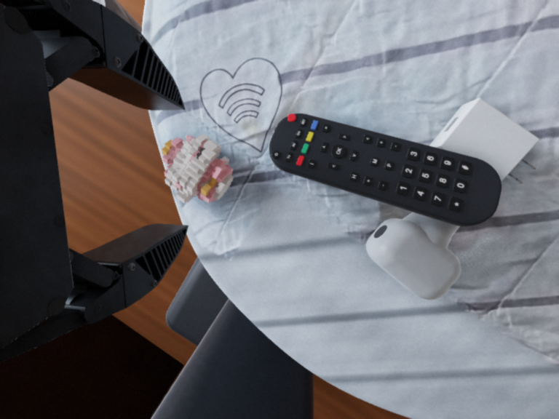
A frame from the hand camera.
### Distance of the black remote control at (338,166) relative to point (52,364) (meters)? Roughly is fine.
1.16 meters.

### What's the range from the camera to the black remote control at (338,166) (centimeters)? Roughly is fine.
17 centimeters.

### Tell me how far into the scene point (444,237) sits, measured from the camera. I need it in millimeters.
167 millimeters.

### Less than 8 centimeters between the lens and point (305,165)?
Nope.

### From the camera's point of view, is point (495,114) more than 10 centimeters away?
Yep.

